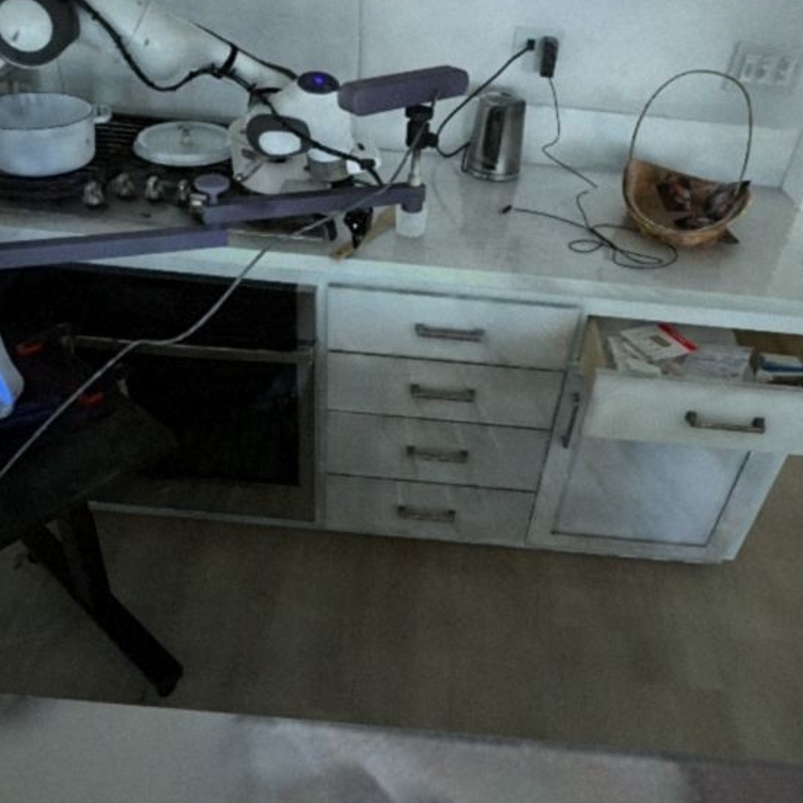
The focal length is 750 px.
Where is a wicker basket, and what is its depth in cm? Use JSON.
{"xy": [636, 181], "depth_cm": 179.9}
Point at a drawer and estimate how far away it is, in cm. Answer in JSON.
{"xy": [427, 519], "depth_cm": 193.2}
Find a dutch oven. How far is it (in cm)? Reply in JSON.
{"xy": [28, 118], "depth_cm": 169.6}
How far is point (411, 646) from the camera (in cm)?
188.4
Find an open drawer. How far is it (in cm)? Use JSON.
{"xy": [698, 423], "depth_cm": 141.7}
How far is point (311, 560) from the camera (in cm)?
207.1
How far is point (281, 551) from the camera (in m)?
2.09
